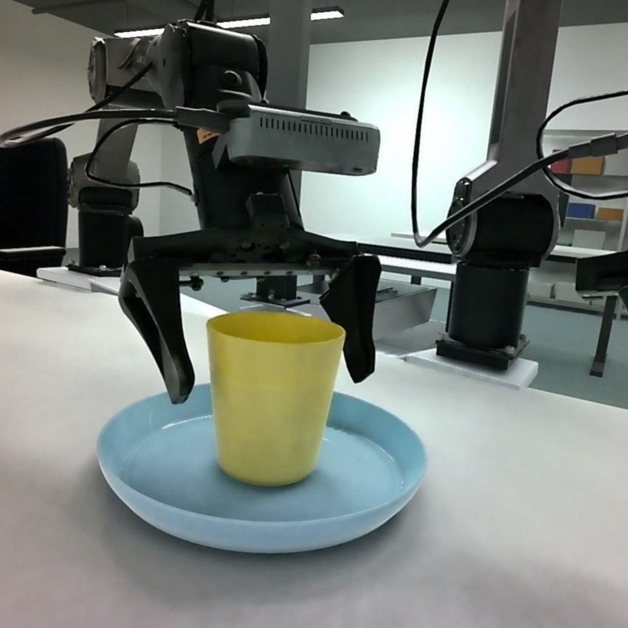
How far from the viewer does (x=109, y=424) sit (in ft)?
1.04

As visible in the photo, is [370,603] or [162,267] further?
[162,267]

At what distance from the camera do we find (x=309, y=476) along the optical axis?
0.31 metres

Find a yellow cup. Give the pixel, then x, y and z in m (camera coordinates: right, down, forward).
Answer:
(285, 425), at (-0.015, 0.057, 0.284)

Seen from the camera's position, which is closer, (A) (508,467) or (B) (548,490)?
(B) (548,490)

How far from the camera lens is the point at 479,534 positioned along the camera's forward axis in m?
0.28

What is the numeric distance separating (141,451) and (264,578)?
5.10 inches

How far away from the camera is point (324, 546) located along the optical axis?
0.822ft

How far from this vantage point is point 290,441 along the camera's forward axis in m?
0.29

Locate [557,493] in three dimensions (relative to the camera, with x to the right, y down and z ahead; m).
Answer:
(0.143, 0.105, 0.325)

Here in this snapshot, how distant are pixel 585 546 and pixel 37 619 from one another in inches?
9.67

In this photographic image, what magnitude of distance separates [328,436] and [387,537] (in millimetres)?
110

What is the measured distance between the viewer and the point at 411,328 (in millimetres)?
1069

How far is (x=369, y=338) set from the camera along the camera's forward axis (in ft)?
1.09

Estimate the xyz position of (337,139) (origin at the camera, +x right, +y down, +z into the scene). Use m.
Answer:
(0.012, -0.091, 0.290)

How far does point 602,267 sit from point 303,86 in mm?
521

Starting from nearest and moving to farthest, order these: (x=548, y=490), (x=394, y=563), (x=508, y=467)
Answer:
(x=394, y=563)
(x=548, y=490)
(x=508, y=467)

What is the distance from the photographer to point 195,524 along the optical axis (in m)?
0.23
